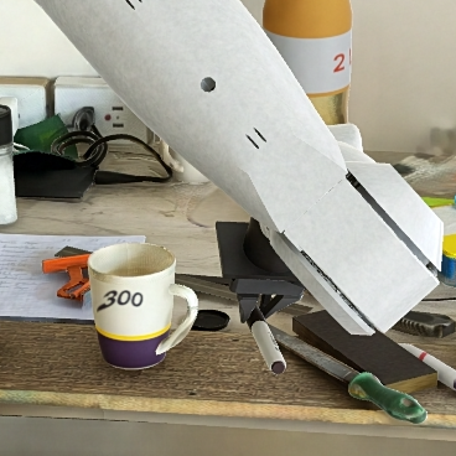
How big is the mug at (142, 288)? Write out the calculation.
Actual size ≈ 12.2 cm
Endpoints: (136, 242), (153, 365)
Size in pixels = √((153 - 136)² + (365 - 242)²) = 124 px
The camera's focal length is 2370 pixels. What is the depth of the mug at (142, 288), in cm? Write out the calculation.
Distance = focal length · actual size / size in pixels = 2370 · 12.2 / 124 = 233.2 cm
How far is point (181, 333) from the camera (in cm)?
229.2
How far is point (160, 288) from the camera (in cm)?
227.8
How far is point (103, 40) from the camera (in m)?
1.704
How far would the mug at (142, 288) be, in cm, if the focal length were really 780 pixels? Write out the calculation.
Distance = focal length · actual size / size in pixels = 780 · 12.2 / 124 = 76.7 cm
